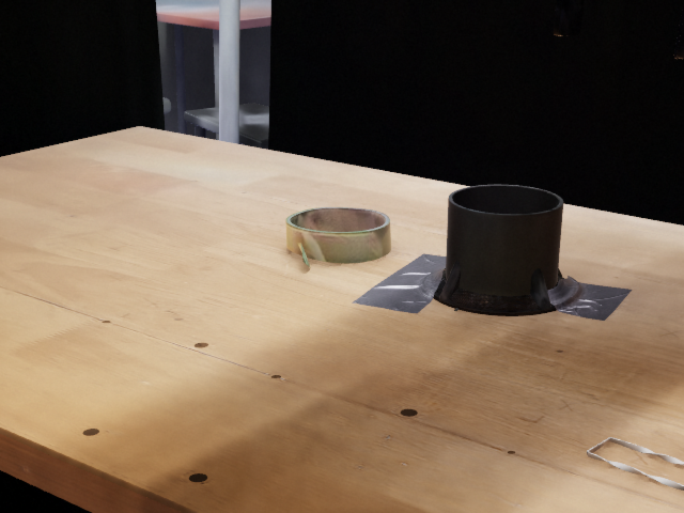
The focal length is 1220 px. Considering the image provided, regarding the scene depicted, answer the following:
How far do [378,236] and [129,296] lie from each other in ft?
0.644

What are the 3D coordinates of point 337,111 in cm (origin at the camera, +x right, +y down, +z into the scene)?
(-0.6, -18.3, 154.0)

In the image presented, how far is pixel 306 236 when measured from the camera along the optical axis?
36.33 inches

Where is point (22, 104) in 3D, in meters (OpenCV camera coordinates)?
(-0.347, -0.166, 1.327)

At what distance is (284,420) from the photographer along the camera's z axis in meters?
0.666

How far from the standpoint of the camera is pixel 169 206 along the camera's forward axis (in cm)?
107.5

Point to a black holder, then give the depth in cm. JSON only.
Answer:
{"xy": [492, 279], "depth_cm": 82.7}

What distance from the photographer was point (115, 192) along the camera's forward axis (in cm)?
111.9

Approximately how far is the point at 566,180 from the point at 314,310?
24.26 inches

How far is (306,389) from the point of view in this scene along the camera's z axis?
705mm

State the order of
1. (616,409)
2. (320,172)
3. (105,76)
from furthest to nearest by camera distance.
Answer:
(105,76)
(320,172)
(616,409)

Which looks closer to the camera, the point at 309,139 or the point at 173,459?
the point at 173,459

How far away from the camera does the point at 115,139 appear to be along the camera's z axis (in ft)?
4.372

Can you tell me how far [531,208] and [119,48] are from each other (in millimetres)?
740

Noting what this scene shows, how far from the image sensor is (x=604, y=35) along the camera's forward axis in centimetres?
128.2

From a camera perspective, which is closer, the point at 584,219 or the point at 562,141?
the point at 584,219

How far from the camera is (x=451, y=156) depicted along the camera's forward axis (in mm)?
1472

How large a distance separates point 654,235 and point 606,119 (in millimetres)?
335

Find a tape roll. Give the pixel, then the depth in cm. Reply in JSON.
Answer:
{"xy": [361, 242], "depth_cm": 92.0}
